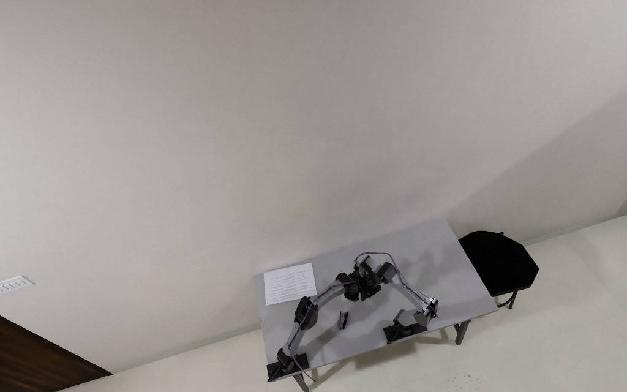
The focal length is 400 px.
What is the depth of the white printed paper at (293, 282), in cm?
229.0
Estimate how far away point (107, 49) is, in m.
1.217
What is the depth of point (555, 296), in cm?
274.4
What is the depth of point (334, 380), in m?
2.630
